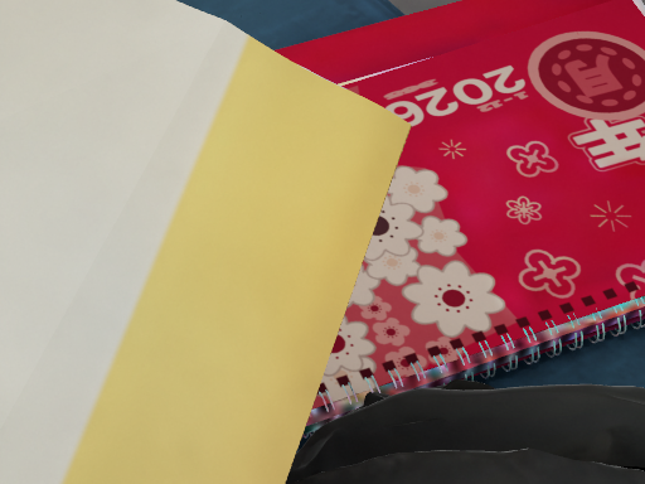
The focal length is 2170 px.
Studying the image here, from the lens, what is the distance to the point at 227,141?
0.531 metres

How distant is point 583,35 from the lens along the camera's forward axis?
2.786 feet

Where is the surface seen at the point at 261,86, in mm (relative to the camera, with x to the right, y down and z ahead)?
(-15, -39, 539)

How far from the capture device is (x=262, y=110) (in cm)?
53.8

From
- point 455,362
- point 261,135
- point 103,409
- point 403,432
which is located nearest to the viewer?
point 103,409

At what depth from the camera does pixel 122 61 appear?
526 mm

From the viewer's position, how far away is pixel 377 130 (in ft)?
1.802

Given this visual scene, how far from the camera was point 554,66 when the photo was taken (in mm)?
838

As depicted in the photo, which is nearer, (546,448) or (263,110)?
(263,110)

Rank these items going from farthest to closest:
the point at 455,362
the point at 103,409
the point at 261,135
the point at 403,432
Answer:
1. the point at 455,362
2. the point at 403,432
3. the point at 261,135
4. the point at 103,409

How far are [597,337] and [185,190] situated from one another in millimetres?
274

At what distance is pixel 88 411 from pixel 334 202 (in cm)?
8.6

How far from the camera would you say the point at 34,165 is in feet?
1.674

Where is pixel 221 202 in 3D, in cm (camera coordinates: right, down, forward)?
(-2.5, -1.0, 52.5)

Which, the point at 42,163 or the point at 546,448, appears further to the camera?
the point at 546,448

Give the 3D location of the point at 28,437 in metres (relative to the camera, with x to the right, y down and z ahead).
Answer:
(-0.066, 0.044, 0.486)

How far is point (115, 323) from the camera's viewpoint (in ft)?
1.653

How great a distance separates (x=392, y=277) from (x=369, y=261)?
11 millimetres

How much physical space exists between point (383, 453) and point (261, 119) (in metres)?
0.177

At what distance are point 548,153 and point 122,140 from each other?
317mm

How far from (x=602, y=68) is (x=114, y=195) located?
0.364m

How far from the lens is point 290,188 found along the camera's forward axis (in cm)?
53.4

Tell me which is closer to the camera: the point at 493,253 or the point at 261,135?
the point at 261,135
